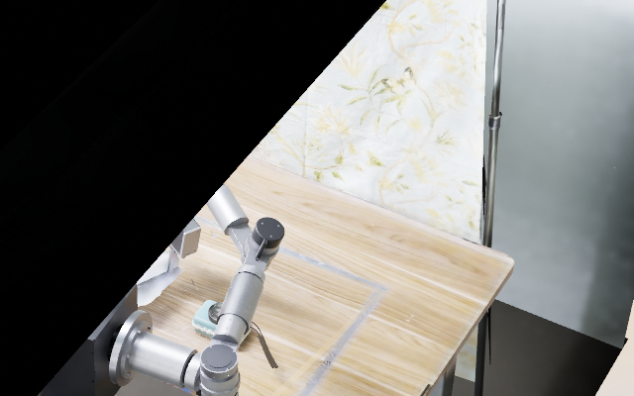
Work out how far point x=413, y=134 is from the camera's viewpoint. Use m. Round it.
4.4

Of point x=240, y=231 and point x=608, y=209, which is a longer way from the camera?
point x=608, y=209

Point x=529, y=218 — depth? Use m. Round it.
5.4

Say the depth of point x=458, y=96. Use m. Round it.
4.3

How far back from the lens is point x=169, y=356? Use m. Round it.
3.8

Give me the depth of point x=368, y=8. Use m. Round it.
2.5

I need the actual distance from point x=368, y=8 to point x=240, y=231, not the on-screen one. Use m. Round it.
1.5

